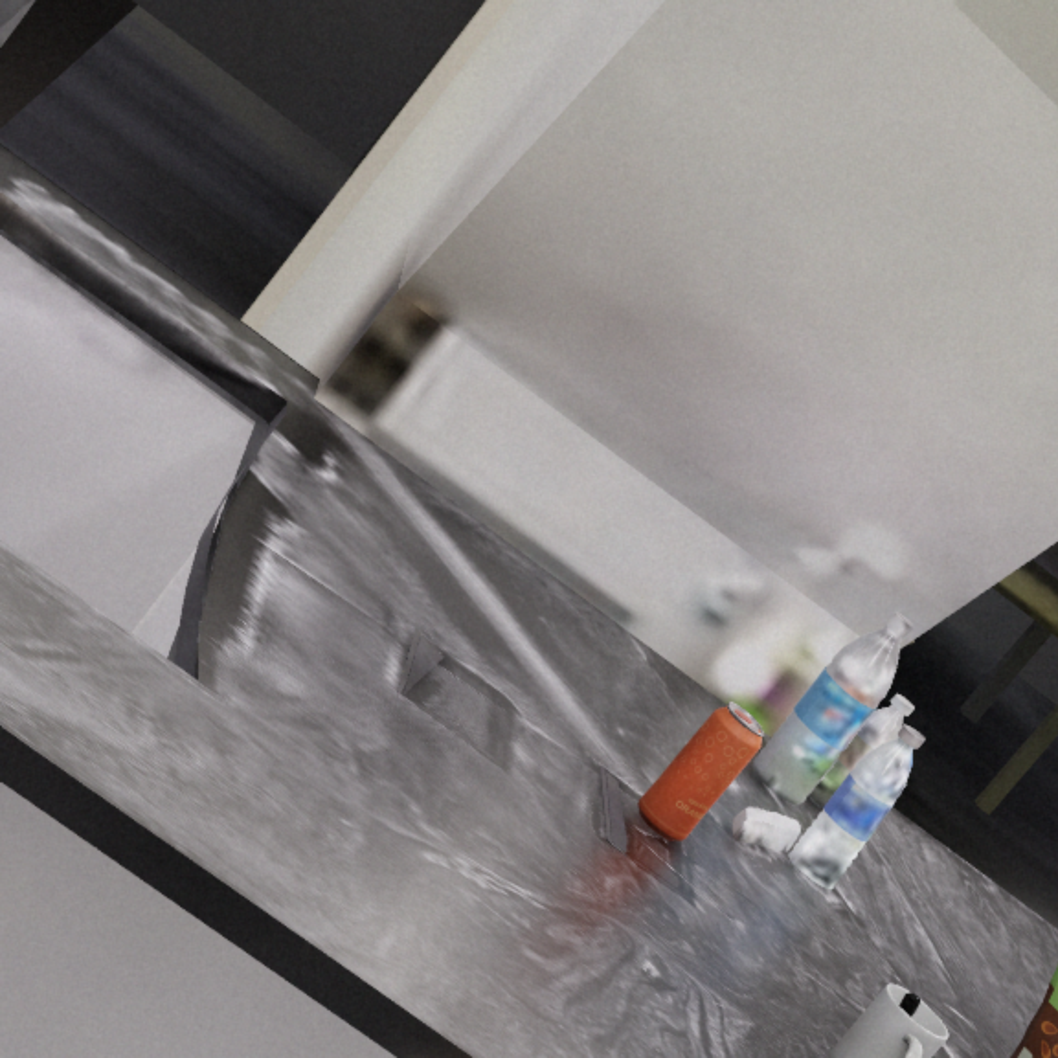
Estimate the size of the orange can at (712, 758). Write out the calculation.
Physical size ≈ 16.4 cm
Opposite edges: (653, 829), (750, 714)
Apparent size = √((750 − 653)² + (829 − 714)²) = 150 px
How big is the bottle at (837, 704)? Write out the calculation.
Physical size ≈ 24.9 cm
Opposite edges: (771, 790), (893, 632)
Apparent size = √((893 − 771)² + (790 − 632)²) = 200 px
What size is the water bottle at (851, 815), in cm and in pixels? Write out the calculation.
Physical size ≈ 19.7 cm
Opposite edges: (806, 877), (905, 742)
Apparent size = √((905 − 806)² + (877 − 742)²) = 167 px
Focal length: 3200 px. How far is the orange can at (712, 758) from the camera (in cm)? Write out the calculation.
Distance = focal length × physical size ÷ apparent size = 3200 × 16.4 ÷ 150 = 349.9 cm
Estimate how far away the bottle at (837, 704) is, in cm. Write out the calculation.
Distance = focal length × physical size ÷ apparent size = 3200 × 24.9 ÷ 200 = 398.4 cm
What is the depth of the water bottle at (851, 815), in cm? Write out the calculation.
Distance = focal length × physical size ÷ apparent size = 3200 × 19.7 ÷ 167 = 377.5 cm
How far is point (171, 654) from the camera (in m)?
3.058
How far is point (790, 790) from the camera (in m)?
3.968
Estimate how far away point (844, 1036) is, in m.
3.257
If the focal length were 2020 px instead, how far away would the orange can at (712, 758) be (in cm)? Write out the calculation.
Distance = focal length × physical size ÷ apparent size = 2020 × 16.4 ÷ 150 = 220.9 cm
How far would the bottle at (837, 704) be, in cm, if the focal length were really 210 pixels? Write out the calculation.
Distance = focal length × physical size ÷ apparent size = 210 × 24.9 ÷ 200 = 26.1 cm
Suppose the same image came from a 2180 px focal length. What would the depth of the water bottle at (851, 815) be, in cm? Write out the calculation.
Distance = focal length × physical size ÷ apparent size = 2180 × 19.7 ÷ 167 = 257.2 cm
